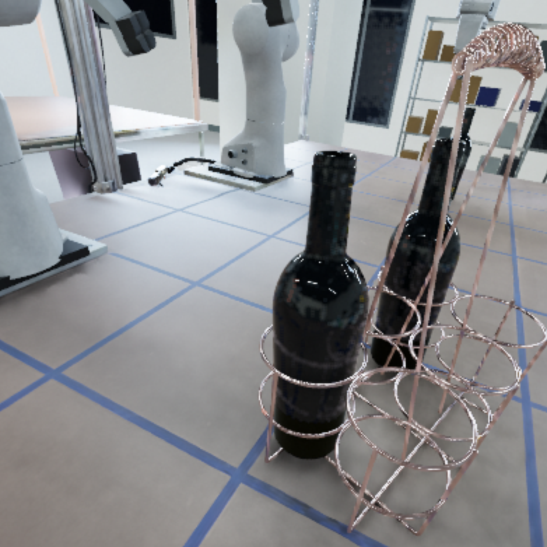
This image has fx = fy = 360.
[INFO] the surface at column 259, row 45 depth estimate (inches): 36.0
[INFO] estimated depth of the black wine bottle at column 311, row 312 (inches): 9.4
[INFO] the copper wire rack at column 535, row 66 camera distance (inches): 9.1
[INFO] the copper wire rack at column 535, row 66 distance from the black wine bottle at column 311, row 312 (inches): 8.1
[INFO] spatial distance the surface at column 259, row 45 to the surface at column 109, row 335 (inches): 30.3
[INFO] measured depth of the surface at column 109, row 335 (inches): 18.2
